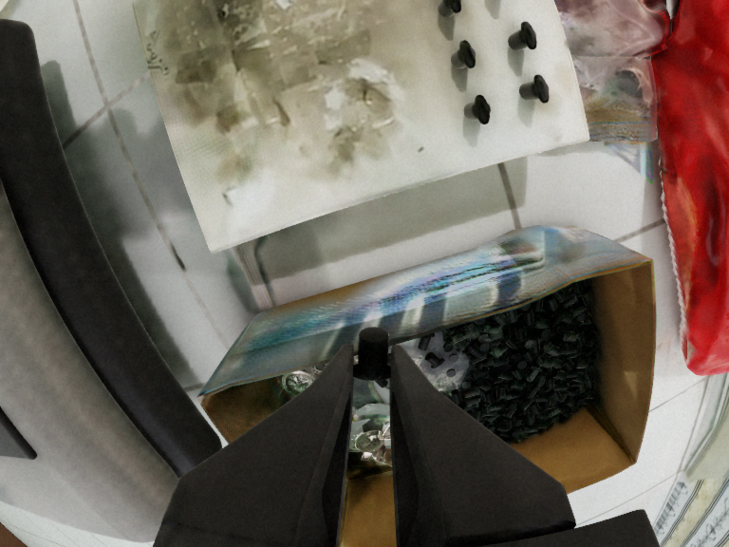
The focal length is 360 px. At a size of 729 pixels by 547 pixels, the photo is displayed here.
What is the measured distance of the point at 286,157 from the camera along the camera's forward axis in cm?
18.1

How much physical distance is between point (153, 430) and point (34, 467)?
0.117m

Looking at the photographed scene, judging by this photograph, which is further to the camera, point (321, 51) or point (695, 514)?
point (695, 514)

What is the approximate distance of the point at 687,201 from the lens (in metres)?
0.214

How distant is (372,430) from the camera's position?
1.237ft

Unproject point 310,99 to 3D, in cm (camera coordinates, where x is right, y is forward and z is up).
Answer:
(-2.8, 17.0, 9.0)

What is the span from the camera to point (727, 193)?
0.172 meters

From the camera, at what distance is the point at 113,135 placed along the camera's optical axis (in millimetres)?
267

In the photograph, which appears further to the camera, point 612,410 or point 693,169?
point 612,410

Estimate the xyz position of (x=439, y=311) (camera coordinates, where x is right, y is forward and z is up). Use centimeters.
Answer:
(4.9, 22.8, -2.5)

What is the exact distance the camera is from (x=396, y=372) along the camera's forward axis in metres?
0.091

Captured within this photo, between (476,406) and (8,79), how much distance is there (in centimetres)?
53.3

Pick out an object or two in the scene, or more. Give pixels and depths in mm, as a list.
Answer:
- black peg [379,367]: 108 mm

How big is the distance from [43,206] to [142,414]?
0.187 meters

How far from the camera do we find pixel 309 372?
1.158 feet

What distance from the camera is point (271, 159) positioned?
7.16 inches

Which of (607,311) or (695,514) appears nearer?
(607,311)

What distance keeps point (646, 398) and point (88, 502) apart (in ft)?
1.507
